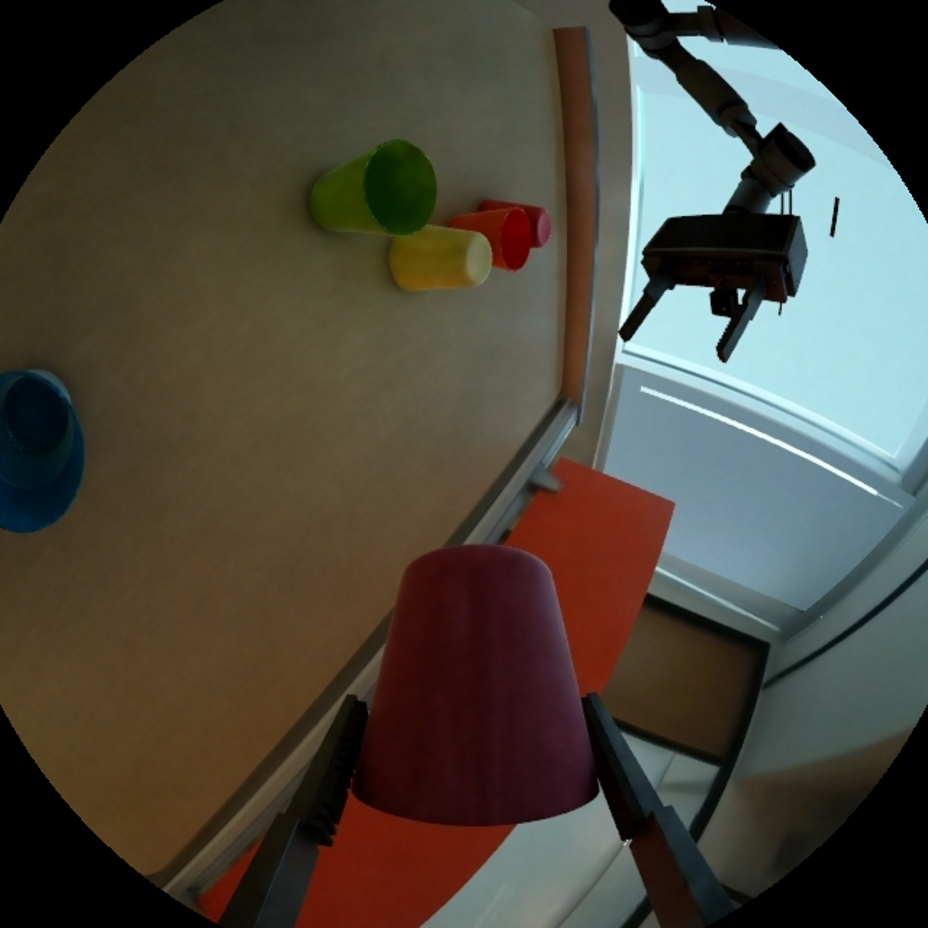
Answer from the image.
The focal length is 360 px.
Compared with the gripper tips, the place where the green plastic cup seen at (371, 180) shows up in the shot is higher.
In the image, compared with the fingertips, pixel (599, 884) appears lower.
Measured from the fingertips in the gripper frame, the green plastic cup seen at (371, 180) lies 8.1cm left, 31.6cm up and 15.3cm forward.
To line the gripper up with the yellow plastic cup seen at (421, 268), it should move 4.4cm left and 25.7cm up.
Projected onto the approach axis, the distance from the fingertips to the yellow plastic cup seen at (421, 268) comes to 22.5cm.
